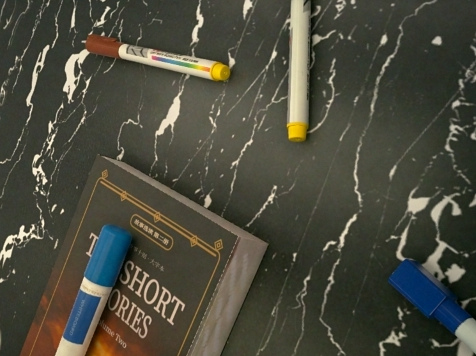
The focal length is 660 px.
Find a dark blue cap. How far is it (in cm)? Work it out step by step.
Position in the image: (411, 286)
Opposite edges: (398, 267), (461, 324)
Apparent size = sqrt((461 - 398)**2 + (324 - 267)**2) = 85 px
True size ~ 3.3 cm
Distance = focal length * true size / apparent size = 660 * 3.3 / 85 = 25.6 cm
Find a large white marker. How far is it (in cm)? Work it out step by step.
Position in the image: (85, 325)
Opposite edges: (61, 338), (87, 348)
Apparent size = sqrt((87 - 61)**2 + (348 - 338)**2) = 28 px
True size ~ 1.6 cm
Distance = focal length * true size / apparent size = 660 * 1.6 / 28 = 37.7 cm
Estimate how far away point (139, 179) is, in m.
0.39
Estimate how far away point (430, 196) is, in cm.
28.5
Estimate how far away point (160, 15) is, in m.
0.44
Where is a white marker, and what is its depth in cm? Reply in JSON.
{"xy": [473, 336], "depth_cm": 25.2}
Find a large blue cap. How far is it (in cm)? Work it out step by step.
Position in the image: (101, 268)
Opposite edges: (97, 284), (119, 227)
Apparent size = sqrt((119 - 97)**2 + (284 - 227)**2) = 61 px
True size ~ 3.4 cm
Distance = focal length * true size / apparent size = 660 * 3.4 / 61 = 36.8 cm
